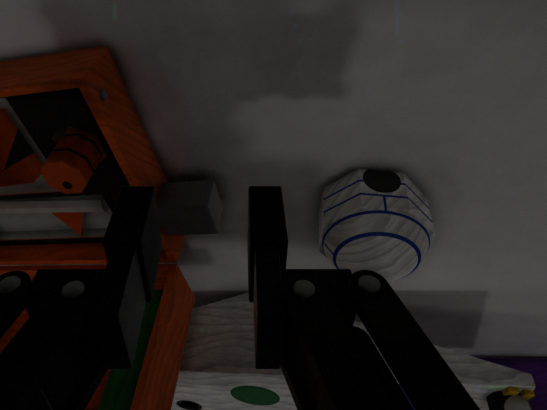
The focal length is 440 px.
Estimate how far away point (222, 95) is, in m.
0.146
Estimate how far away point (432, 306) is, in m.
0.214
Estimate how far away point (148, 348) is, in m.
0.157
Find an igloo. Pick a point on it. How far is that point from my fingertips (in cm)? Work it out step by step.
Where the fingertips would meet: pixel (204, 213), depth ≈ 9.7 cm
Igloo: pixel (374, 203), depth ≈ 14.6 cm
Ahead = object depth − fingertip depth = 14.6 − 9.7 = 4.9 cm
Right of the fingertips ≈ 5.3 cm
Down from the fingertips ≈ 0.1 cm
Straight-line distance = √(ahead² + right² + down²) = √(4.9² + 5.3² + 0.1²) = 7.2 cm
